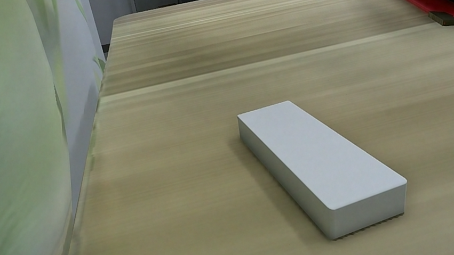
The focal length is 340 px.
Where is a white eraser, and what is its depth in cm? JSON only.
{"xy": [315, 182], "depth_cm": 8.4}
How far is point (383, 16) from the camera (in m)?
0.245
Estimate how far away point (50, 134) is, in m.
0.087
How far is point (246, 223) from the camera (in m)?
0.089
